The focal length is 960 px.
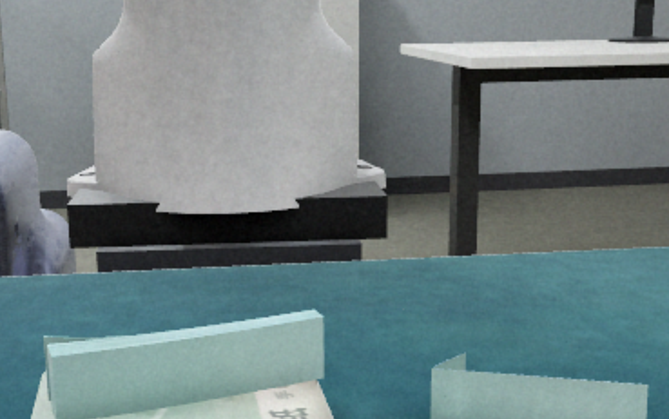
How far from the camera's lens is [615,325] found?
1.242ft

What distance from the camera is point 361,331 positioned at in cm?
37.2

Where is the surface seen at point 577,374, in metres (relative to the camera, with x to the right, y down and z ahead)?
(0.082, 0.056, 0.329)

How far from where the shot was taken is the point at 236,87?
0.50 m

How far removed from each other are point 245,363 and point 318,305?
0.14m

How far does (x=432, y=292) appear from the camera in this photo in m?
0.42

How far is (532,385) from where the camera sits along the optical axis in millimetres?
279

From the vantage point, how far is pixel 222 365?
0.26m

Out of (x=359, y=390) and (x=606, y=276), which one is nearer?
(x=359, y=390)

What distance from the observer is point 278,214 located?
0.52 m

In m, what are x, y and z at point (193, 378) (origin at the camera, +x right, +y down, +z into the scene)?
(-0.038, 0.045, 0.257)

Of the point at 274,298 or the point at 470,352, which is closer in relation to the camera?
the point at 470,352

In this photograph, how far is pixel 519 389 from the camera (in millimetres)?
280

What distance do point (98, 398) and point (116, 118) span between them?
30.2cm

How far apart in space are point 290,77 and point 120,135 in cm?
9.9

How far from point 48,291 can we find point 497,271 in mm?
206

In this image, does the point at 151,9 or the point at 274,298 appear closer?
the point at 274,298

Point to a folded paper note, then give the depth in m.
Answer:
(492, 399), 0.282 m
